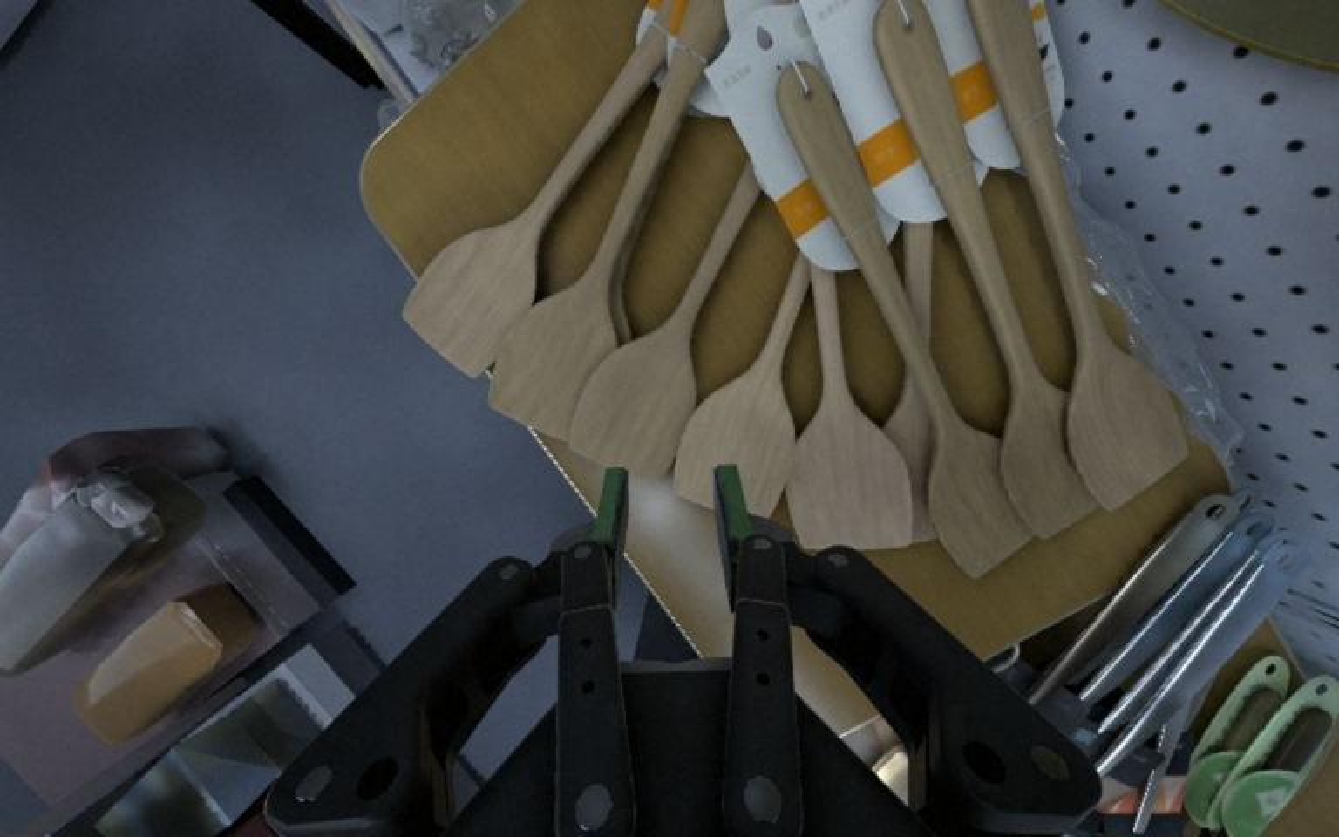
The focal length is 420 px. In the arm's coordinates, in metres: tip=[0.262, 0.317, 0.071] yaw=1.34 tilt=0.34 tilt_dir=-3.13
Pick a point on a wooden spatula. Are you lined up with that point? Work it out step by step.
Wooden spatula: at (933, 171)
Where the gripper would land: (688, 424)
Offset right in the image: about 0.145 m
Offset up in the image: about 0.147 m
Image right, in the arm's axes = (cos(yaw), sin(yaw)) = (cos(1.34), sin(1.34)) = (0.229, 0.973)
Image up, in the arm's axes = (-sin(yaw), cos(yaw)) = (-0.973, 0.229)
Move = offset right * image right + offset up * image up = 0.145 * (0.229, 0.973) + 0.147 * (-0.973, 0.229) = (-0.110, 0.175) m
New position = tip + move = (0.262, 0.317) + (-0.110, 0.175) = (0.152, 0.492) m
Length of the move = sqrt((-0.110)^2 + 0.175^2) = 0.207 m
Lined up (within 0.02 m)? 0.207 >= 0.02, so no
